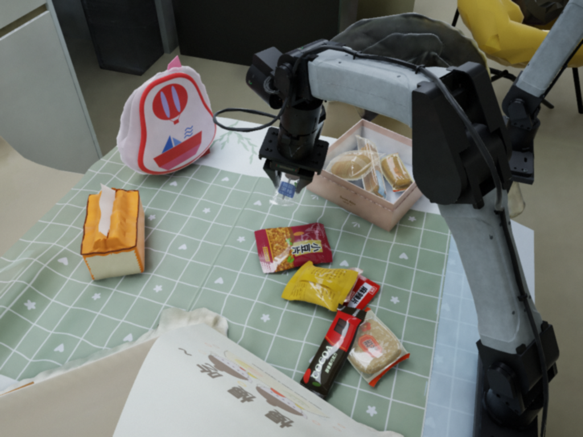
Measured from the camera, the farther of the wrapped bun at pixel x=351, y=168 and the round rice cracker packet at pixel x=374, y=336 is the wrapped bun.
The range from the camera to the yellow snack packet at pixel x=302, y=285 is 832 millimeters.
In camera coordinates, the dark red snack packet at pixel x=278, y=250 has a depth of 908 millimeters.
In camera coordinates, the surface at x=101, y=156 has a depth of 2154 millimeters.
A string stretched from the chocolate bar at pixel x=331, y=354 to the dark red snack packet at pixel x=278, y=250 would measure 229 millimeters.
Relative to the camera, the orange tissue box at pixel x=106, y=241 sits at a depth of 830 millimeters.
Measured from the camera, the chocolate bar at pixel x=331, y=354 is 748 millimeters away.
